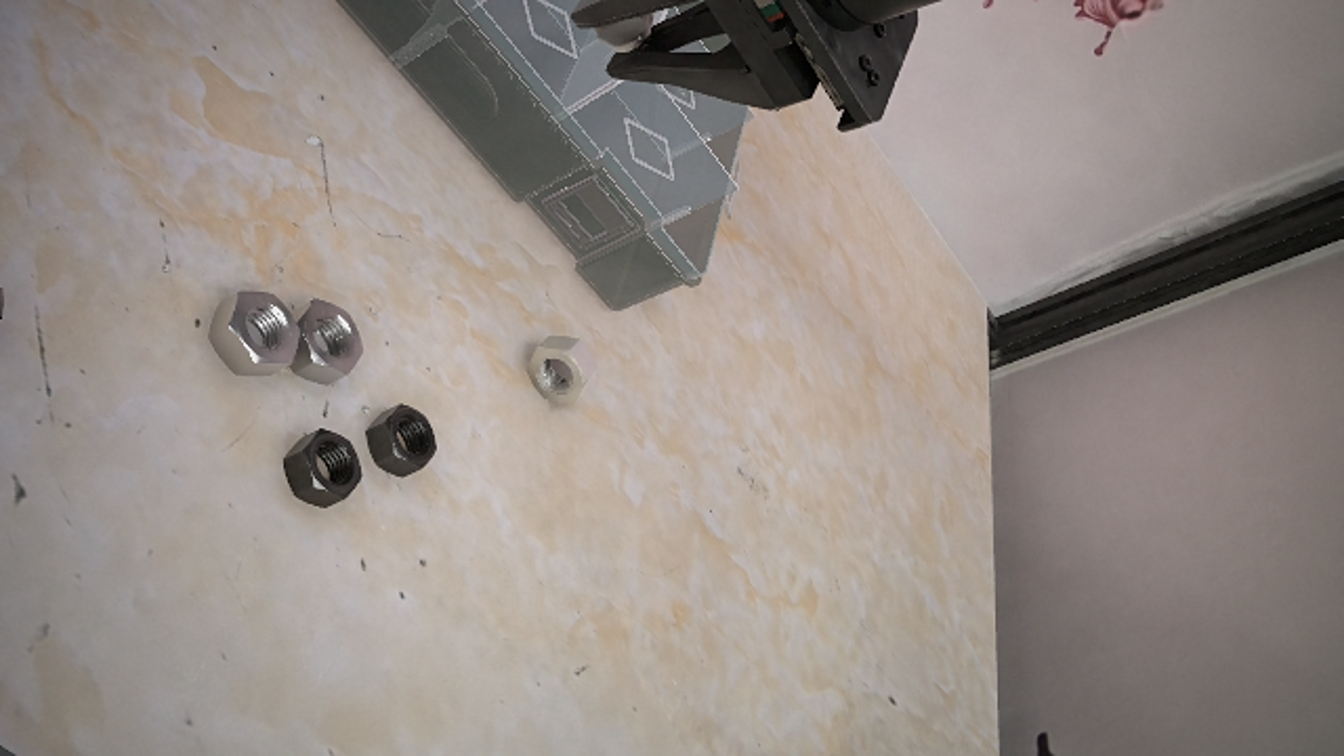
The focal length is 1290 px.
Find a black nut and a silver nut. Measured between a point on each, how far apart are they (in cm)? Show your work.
Black nut: pixel (402, 467), depth: about 42.8 cm
Silver nut: pixel (341, 360), depth: about 41.5 cm
Difference in the image plane: about 3.9 cm
Depth difference = 42.8 - 41.5 = 1.3 cm
Distance = sqrt(difference in the image plane^2 + depth difference^2) = sqrt(3.9^2 + 1.3^2) = 4.1 cm
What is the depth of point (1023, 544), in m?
0.958
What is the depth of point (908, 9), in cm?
40.2
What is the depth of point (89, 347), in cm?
35.6
